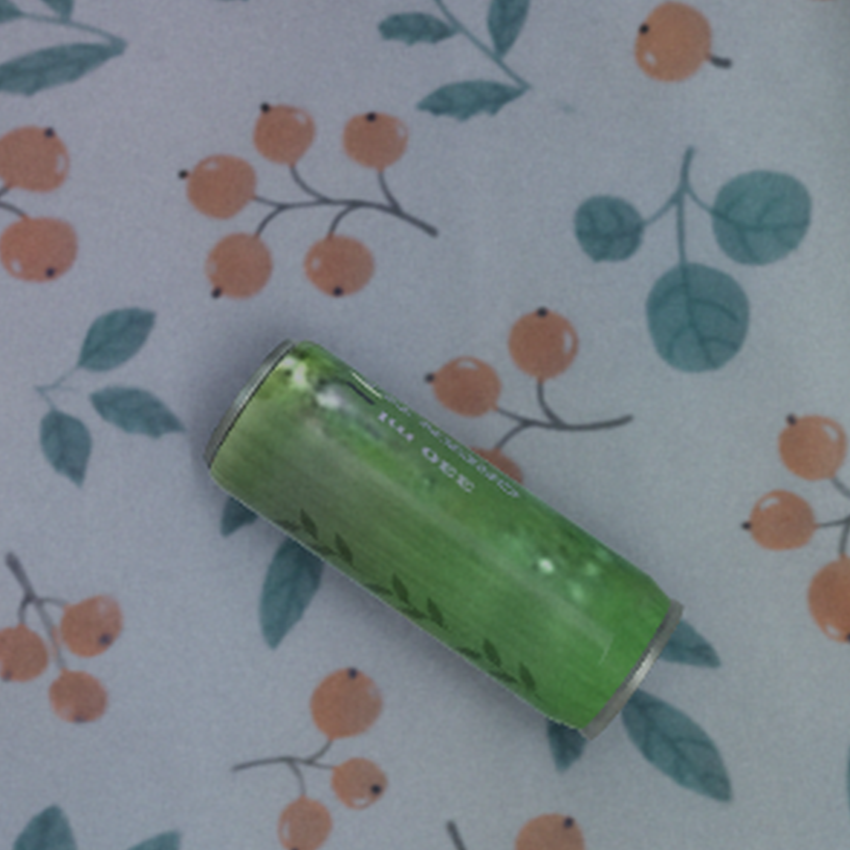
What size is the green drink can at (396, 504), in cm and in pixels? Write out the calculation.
True size ≈ 15.0 cm
Endpoints: (237, 393), (644, 678)
Size in pixels = sqrt((644 - 237)^2 + (678 - 393)^2) = 497 px
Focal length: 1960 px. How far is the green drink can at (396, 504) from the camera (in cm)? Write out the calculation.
Distance from the camera = focal length * true size / size in pixels = 1960 * 15.0 / 497 = 59.2 cm
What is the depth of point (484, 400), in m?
0.65
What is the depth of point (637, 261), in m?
0.65
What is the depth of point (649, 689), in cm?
64.0
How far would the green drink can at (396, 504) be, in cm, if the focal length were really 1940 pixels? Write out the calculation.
Distance from the camera = focal length * true size / size in pixels = 1940 * 15.0 / 497 = 58.6 cm
